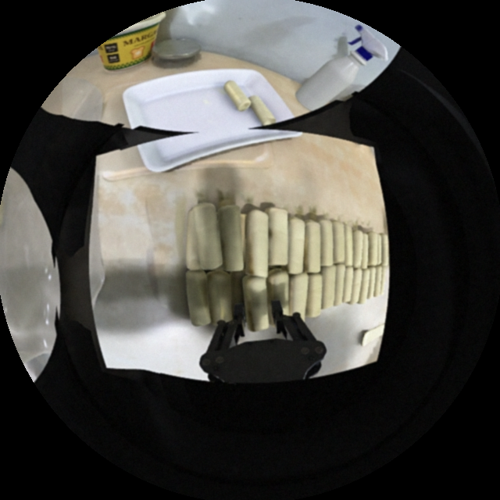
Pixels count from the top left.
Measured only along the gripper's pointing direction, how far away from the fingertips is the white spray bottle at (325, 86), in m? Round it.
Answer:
0.17
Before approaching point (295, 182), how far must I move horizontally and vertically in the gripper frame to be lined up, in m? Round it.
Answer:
0.07 to the right and 0.12 up
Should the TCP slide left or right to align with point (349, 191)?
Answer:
right
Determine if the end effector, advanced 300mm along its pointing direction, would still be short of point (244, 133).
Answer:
No
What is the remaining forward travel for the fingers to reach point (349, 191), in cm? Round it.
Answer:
19
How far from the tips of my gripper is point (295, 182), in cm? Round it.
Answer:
20
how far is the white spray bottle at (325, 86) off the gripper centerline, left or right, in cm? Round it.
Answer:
14 to the right
